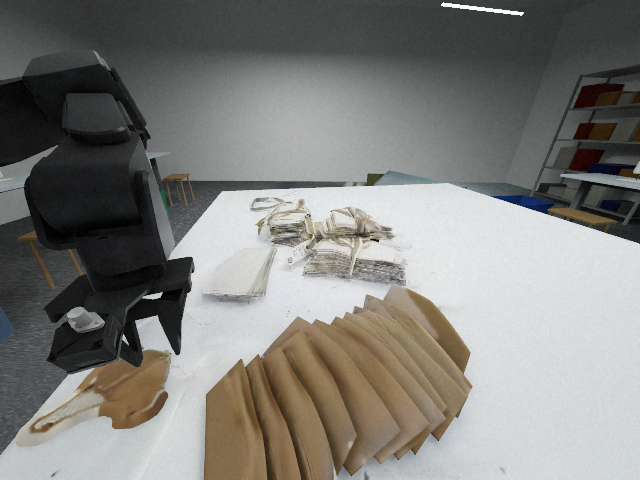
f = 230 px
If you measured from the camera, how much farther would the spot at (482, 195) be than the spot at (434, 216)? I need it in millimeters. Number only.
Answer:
275
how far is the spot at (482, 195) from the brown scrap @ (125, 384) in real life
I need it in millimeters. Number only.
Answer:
1317
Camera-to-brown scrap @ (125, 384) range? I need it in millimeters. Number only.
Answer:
253
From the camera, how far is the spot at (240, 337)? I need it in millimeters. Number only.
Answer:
322
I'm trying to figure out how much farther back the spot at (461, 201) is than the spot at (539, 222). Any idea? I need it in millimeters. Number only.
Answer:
214
